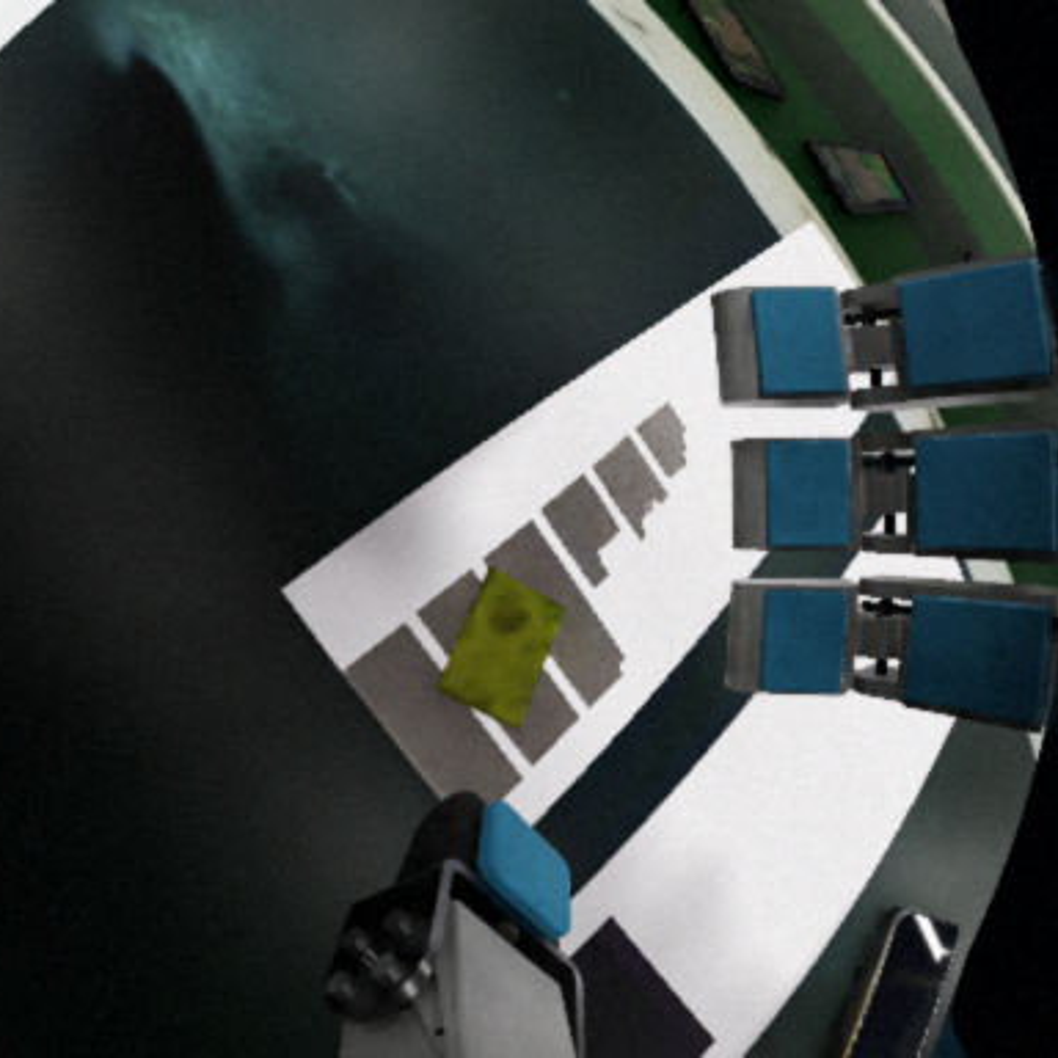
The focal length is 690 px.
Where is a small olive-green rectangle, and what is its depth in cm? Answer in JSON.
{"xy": [519, 640], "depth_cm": 18.4}
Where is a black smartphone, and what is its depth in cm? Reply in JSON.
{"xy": [899, 979], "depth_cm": 22.0}
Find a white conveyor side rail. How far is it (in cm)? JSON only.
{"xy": [728, 122], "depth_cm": 29.5}
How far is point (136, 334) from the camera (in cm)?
15.8
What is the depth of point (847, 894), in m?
0.224
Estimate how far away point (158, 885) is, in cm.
13.5
